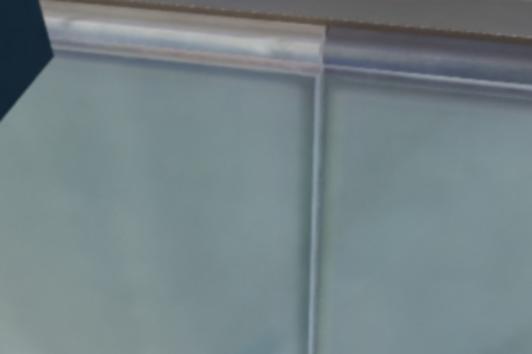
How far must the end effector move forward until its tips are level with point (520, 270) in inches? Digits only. 8.8
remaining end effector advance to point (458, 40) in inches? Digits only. 9.5
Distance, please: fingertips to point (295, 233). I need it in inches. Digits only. 15.5
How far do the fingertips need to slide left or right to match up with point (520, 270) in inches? 6.2 right
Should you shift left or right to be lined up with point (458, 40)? right
